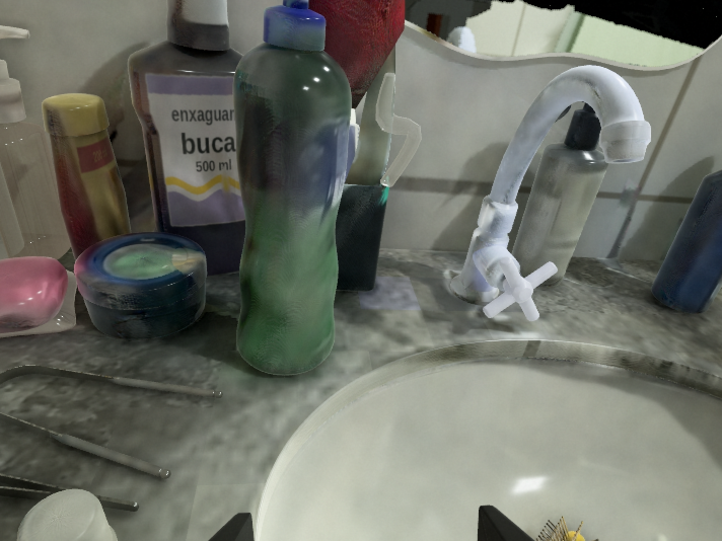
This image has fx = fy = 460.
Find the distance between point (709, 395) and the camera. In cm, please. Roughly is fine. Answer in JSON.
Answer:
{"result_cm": 35}
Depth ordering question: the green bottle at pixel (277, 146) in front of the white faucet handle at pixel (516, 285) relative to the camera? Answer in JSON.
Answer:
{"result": true}
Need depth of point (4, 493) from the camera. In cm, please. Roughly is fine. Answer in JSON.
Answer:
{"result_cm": 21}
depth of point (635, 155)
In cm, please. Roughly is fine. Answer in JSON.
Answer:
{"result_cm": 23}
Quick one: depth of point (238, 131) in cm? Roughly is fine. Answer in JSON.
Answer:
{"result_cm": 22}
